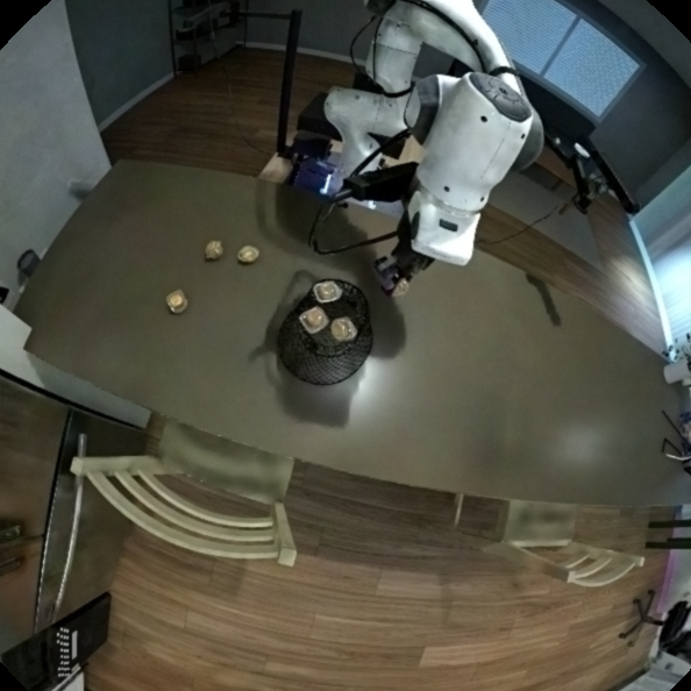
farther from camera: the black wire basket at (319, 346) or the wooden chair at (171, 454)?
The farther one is the wooden chair.
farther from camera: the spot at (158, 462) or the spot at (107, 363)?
The farther one is the spot at (158, 462).
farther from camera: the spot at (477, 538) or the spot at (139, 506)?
The farther one is the spot at (139, 506).
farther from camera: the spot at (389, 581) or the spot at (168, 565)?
The farther one is the spot at (389, 581).
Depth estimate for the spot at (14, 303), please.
About 863 mm.
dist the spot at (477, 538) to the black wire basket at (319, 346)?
I'd say 981 mm.
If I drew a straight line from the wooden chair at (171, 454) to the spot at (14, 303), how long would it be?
Somewhere around 1117 mm.
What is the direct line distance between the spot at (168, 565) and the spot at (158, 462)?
It comes to 845 mm.
